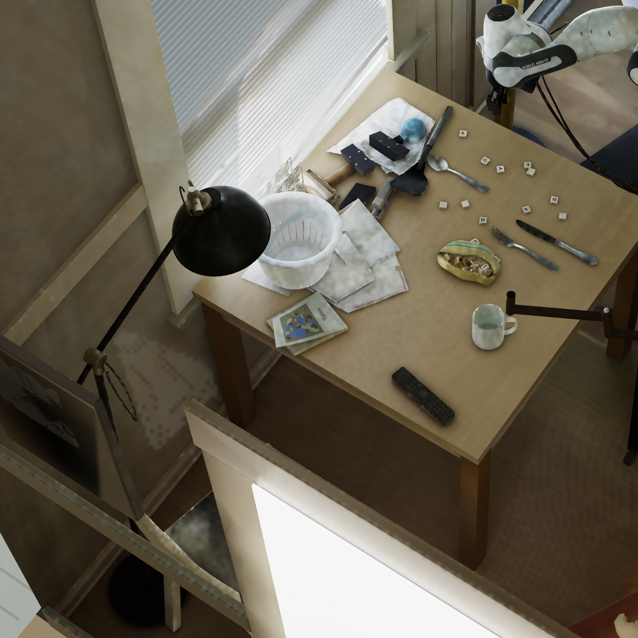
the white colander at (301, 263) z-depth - 4.22 meters.
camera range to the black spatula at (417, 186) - 4.53 meters.
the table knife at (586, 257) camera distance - 4.40 meters.
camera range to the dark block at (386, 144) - 4.58 meters.
